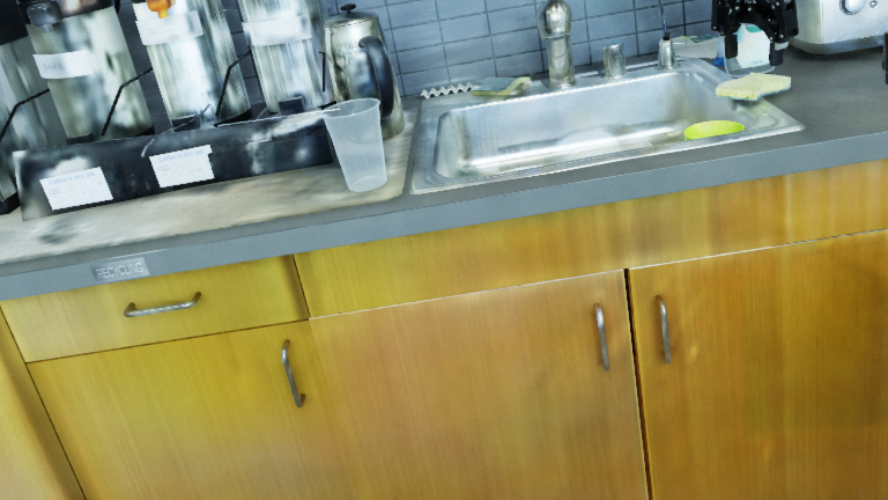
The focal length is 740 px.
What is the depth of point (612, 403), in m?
1.13
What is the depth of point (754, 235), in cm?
103.3
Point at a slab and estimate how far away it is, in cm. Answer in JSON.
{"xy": [156, 219], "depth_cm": 112.0}
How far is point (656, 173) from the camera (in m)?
0.98
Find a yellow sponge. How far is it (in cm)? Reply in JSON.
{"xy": [741, 89], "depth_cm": 114.5}
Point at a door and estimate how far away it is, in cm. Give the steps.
Pixel: (238, 473)
Edges: (83, 491), (345, 450)
Size in pixels = sqrt((345 - 83)^2 + (491 - 450)^2) = 265 px
Real size: about 43.5 cm
Depth = focal length * real size / size in pixels = 740 * 43.5 / 265 = 121.5 cm
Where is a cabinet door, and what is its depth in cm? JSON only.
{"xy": [754, 396], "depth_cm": 112.9}
